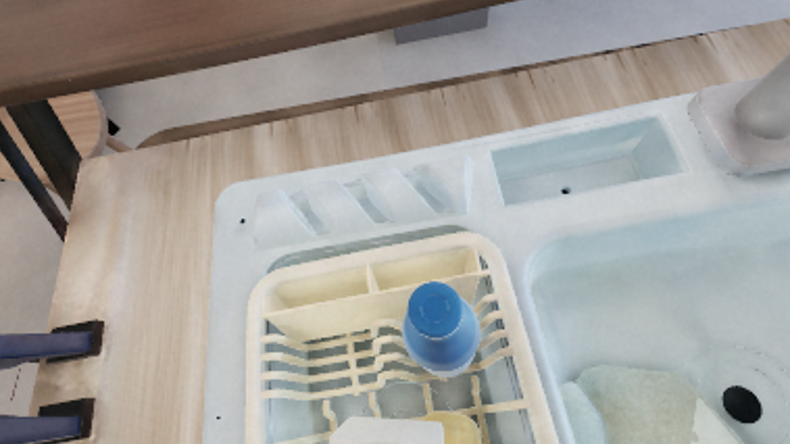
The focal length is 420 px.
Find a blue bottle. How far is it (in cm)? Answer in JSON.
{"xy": [451, 324], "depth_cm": 12.7}
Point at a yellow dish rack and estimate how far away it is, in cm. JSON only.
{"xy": [288, 305], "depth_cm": 23.5}
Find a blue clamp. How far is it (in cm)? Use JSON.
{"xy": [57, 351], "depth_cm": 27.5}
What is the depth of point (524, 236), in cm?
21.4
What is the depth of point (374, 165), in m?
0.242
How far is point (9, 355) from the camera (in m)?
0.265
